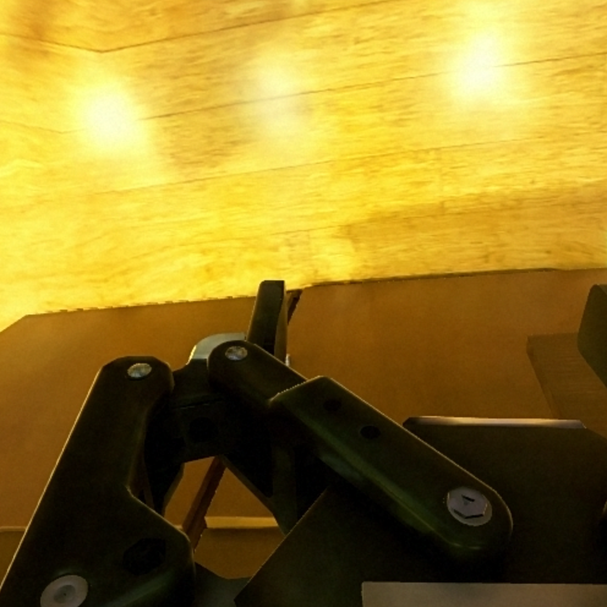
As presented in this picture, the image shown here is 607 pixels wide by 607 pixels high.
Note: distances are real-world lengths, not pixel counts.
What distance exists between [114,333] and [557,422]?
47.55 inches

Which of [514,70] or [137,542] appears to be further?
[514,70]

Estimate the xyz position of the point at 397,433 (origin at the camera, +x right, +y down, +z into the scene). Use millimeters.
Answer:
(14, 20, 83)

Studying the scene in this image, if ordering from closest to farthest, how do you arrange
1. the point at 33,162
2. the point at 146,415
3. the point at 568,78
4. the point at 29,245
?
the point at 146,415 < the point at 568,78 < the point at 33,162 < the point at 29,245

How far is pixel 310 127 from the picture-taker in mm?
1140

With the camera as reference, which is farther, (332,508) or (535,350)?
(535,350)

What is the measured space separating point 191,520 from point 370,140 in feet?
2.650

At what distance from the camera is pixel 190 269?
1.317 m

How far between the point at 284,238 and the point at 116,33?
52.8cm

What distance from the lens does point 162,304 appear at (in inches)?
52.75

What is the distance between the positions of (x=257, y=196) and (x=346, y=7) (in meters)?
0.409

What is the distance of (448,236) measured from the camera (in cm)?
118.2

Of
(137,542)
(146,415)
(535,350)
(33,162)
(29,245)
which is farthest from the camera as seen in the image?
(29,245)

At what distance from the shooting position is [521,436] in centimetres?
9.3

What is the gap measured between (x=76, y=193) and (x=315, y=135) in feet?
1.876

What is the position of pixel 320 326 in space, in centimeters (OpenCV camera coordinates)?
(3.3, 4.4, 105.6)

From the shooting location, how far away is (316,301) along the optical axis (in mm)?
1172

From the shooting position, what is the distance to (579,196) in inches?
43.45

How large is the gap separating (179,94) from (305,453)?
1.187m

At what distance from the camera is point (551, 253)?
115.9 cm

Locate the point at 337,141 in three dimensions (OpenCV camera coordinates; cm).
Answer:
(7.1, -33.6, 114.2)

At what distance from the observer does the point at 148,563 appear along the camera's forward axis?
74 millimetres

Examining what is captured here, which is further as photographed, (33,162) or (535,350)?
(33,162)
